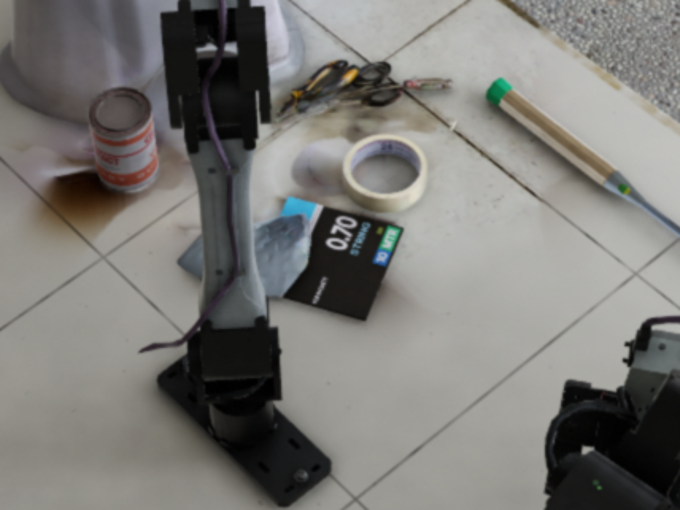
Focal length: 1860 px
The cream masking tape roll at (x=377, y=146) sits seven feet from the camera.
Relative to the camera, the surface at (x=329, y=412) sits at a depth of six feet.
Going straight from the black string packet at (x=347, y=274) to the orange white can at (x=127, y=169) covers one foot.
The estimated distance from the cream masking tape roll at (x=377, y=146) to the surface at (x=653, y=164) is one foot.
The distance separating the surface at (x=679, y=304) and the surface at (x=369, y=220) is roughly one foot.
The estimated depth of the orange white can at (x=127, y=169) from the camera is seven feet.
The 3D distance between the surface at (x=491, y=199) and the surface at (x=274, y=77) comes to one foot.
